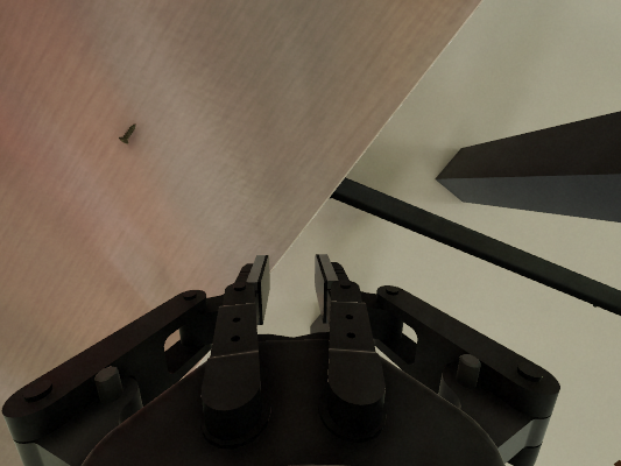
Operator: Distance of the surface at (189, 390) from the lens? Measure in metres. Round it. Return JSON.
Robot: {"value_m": 0.06}
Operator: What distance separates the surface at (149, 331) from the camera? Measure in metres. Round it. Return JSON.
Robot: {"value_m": 0.08}
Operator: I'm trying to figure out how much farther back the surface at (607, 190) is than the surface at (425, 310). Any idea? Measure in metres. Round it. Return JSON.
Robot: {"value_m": 0.36}
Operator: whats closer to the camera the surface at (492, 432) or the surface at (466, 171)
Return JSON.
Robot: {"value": "surface at (492, 432)"}
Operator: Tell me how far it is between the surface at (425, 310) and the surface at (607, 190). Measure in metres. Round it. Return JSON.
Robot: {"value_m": 0.59}
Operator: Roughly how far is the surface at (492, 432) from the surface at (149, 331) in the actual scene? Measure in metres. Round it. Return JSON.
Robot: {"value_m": 0.10}
